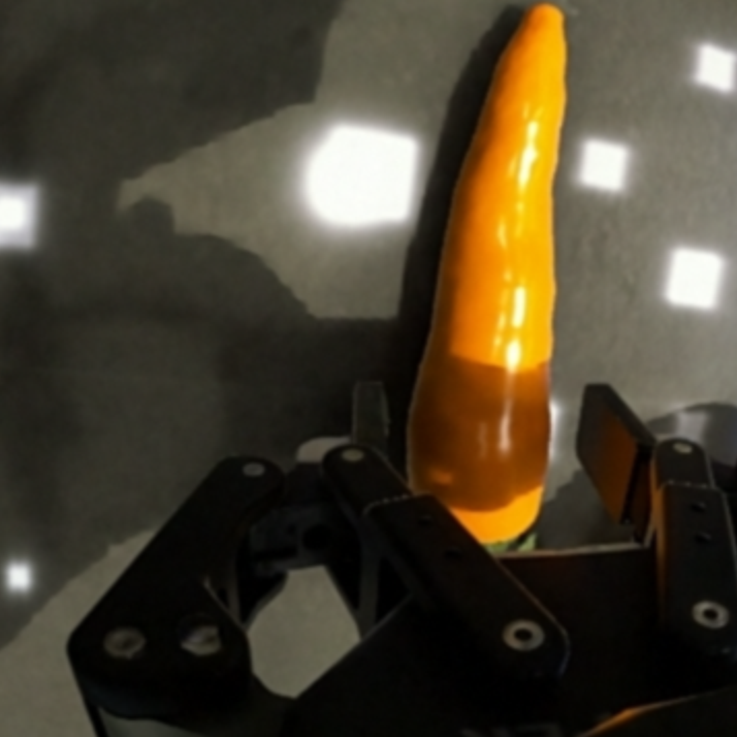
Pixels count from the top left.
From where the picture was taken, the orange carrot at (498, 362) is about one hundred forty-eight millimetres away.
The real-world distance between the point at (711, 424) and the orange carrot at (498, 362) is approximately one hundred twenty-nine millimetres.
The actual distance between the point at (587, 87) and the point at (298, 248) is close to ninety-three millimetres.
The vector from the point at (643, 508) to the point at (700, 230) has a length of one hundred nine millimetres.
The depth of the point at (587, 87) is one hundred sixty-three millimetres.
Measured from the camera, the point at (391, 75) is one hundred forty-seven millimetres away.
